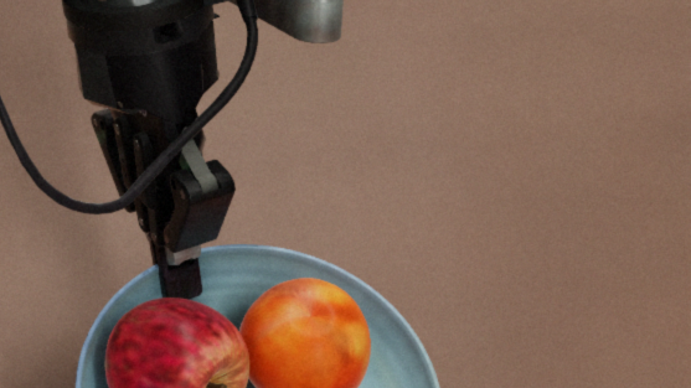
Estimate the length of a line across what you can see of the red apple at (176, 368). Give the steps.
True size ≈ 7.5 cm
Endpoints: (105, 368), (249, 368)
Size in pixels = 249 - 105 = 144 px
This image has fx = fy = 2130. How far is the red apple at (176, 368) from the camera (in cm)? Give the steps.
Depth = focal length × true size / size in pixels = 2130 × 7.5 / 144 = 110.9 cm
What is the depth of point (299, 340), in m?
1.102
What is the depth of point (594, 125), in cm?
142.3
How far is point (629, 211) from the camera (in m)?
1.376
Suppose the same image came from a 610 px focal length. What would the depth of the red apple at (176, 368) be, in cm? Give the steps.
Depth = focal length × true size / size in pixels = 610 × 7.5 / 144 = 31.8 cm
